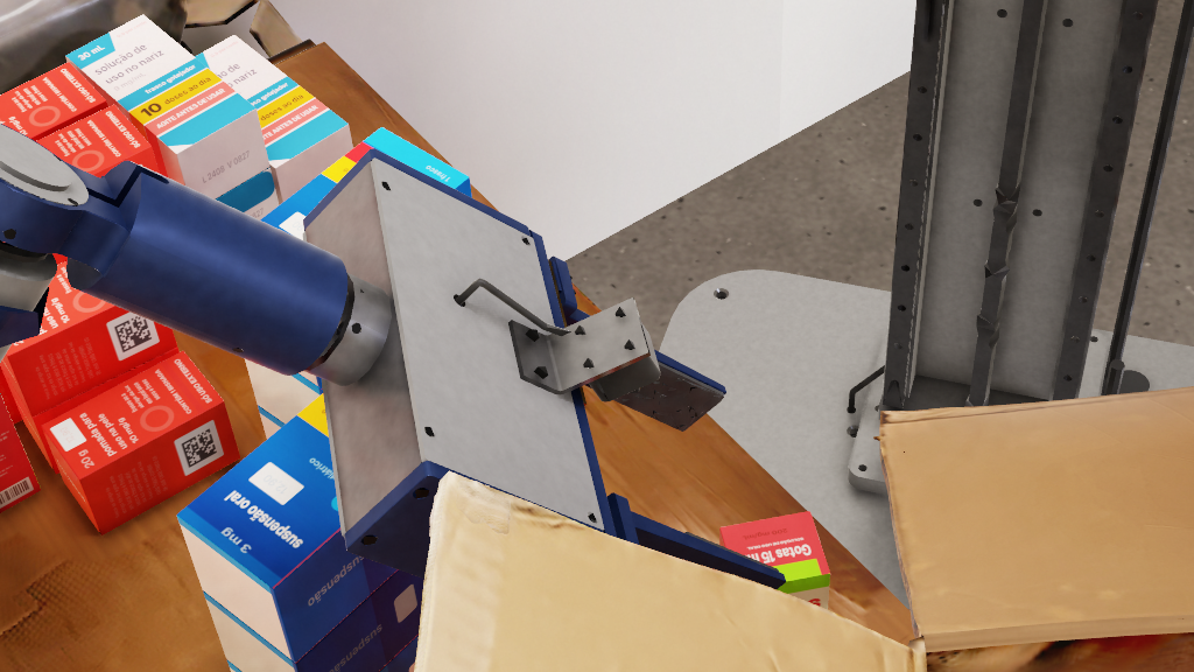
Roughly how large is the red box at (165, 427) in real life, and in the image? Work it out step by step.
Physical span: about 8.6 cm
Endpoints: (65, 484), (221, 397)
Span in pixels = sqrt((221 - 65)^2 + (484 - 397)^2) = 179 px
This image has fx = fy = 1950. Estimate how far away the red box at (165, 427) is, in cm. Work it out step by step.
Depth = focal length * physical span / span in pixels = 1950 * 8.6 / 179 = 93.7 cm
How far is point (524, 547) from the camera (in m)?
0.496
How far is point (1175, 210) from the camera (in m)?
2.140
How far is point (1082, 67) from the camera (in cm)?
121.7
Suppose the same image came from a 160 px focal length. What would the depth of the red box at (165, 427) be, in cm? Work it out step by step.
Depth = focal length * physical span / span in pixels = 160 * 8.6 / 179 = 7.7 cm
